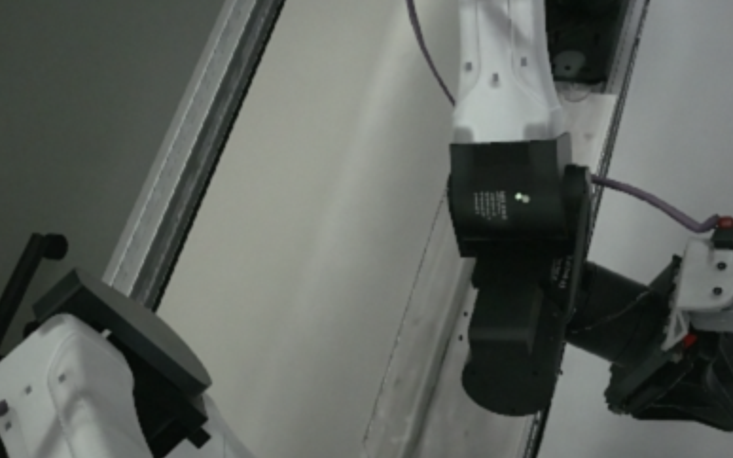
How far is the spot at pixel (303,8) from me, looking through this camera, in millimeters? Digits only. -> 1137
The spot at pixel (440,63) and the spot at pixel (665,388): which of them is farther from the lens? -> spot at pixel (440,63)
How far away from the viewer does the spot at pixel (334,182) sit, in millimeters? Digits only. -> 1018
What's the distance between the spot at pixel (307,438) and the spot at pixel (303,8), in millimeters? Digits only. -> 501
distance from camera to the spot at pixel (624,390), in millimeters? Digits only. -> 664
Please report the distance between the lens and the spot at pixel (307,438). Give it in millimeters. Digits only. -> 907
